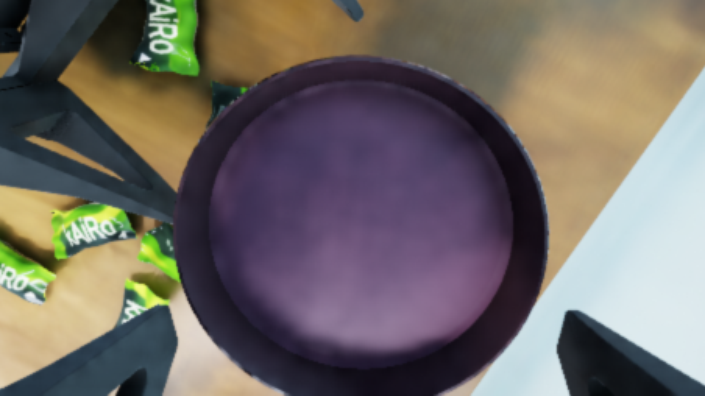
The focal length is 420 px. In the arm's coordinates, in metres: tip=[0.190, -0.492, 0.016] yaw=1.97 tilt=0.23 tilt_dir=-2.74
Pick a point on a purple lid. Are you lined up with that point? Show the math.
Purple lid: pixel (375, 201)
Where the gripper would land: (364, 300)
Error right in the image ≈ 0.003 m
Error up in the image ≈ 0.029 m
Image right, in the arm's axes = (cos(yaw), sin(yaw)) = (cos(1.97), sin(1.97)) = (-0.389, 0.921)
Image up, in the arm's axes = (-sin(yaw), cos(yaw)) = (-0.921, -0.389)
Move = error right · image right + error up · image up = 0.003 · (-0.389, 0.921) + 0.029 · (-0.921, -0.389) = (-0.028, -0.009) m
Target = tip + move = (0.190, -0.492) + (-0.028, -0.009) = (0.162, -0.501) m
Distance to move = √((-0.028)² + (-0.009)²) = 0.029 m
Lined up (within 0.02 m)? 0.029 ≥ 0.02, so no
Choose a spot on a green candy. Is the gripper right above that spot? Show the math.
Green candy: pixel (162, 31)
Where the gripper would land: (364, 300)
Error right in the image ≈ -0.089 m
Error up in the image ≈ 0.084 m
Image right, in the arm's axes = (cos(yaw), sin(yaw)) = (cos(1.97), sin(1.97)) = (-0.389, 0.921)
Image up, in the arm's axes = (-sin(yaw), cos(yaw)) = (-0.921, -0.389)
Move = error right · image right + error up · image up = -0.089 · (-0.389, 0.921) + 0.084 · (-0.921, -0.389) = (-0.043, -0.115) m
Target = tip + move = (0.190, -0.492) + (-0.043, -0.115) = (0.147, -0.607) m
Distance to move = √((-0.043)² + (-0.115)²) = 0.123 m
Lined up (within 0.02 m)? 0.123 ≥ 0.02, so no
